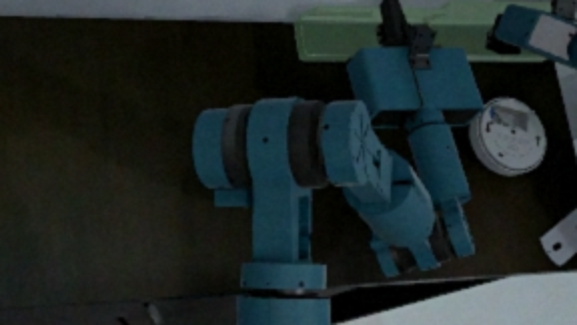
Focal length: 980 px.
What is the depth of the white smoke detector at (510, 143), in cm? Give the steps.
Real span ≈ 9.9 cm
Endpoints: (490, 102), (525, 172)
Apparent span = √((525 − 490)² + (172 − 102)²) = 78 px
Distance = focal length × real span ÷ apparent span = 980 × 9.9 ÷ 78 = 124.4 cm
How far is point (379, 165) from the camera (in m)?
0.899
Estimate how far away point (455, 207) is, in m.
1.074
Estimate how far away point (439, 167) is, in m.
1.093
